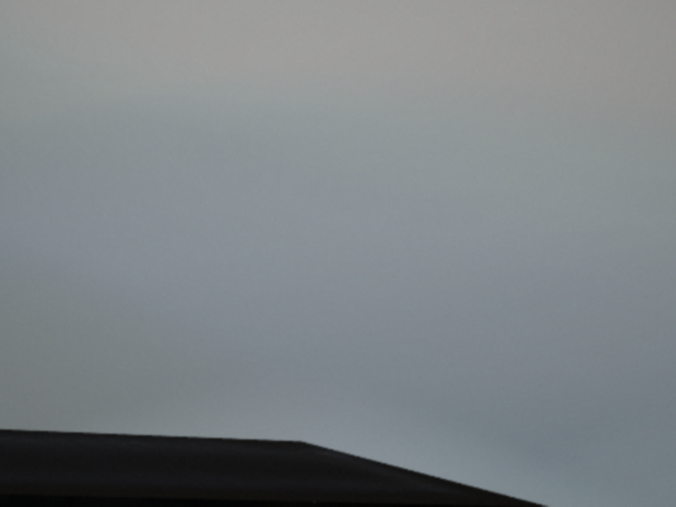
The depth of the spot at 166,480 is 58.6 centimetres.
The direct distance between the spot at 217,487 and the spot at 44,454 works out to 4.0 centimetres.
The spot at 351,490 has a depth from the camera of 57.2 centimetres.
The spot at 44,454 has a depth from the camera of 60.6 centimetres.
